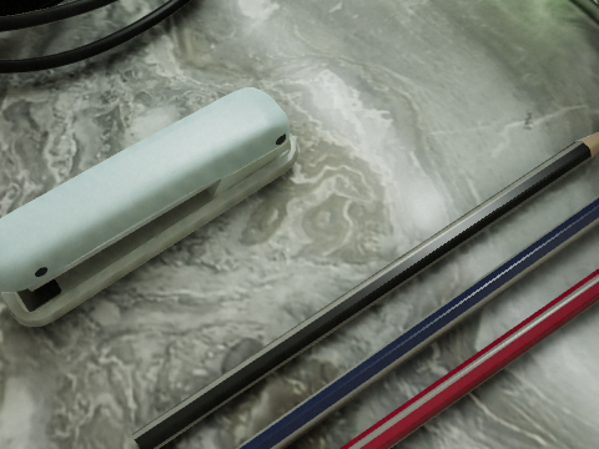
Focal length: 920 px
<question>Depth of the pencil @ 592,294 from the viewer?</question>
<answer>27.0 centimetres</answer>
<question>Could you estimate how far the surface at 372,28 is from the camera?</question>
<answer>33.4 centimetres</answer>
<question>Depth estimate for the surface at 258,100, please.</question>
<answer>28.7 centimetres</answer>
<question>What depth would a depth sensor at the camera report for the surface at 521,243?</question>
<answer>28.8 centimetres</answer>
